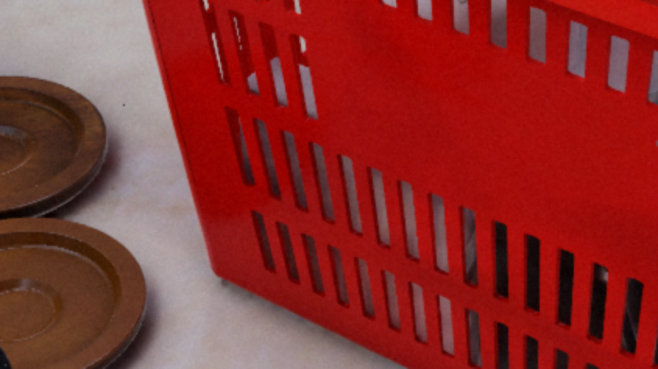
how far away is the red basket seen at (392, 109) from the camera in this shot 598 millimeters
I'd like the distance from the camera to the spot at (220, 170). 686 millimeters
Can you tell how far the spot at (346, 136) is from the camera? 623 millimeters
